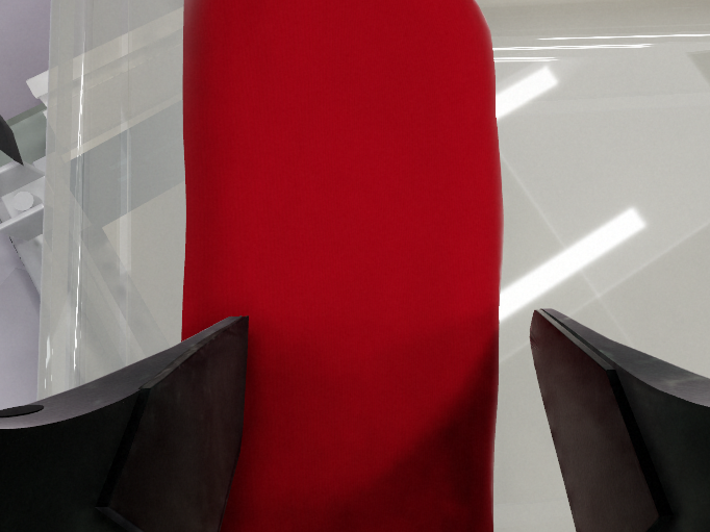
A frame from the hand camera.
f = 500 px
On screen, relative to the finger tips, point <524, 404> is lower.
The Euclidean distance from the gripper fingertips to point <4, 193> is 228 mm.
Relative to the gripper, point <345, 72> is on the left.
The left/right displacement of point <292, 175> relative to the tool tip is 29 mm to the left.
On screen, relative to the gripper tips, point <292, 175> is higher.
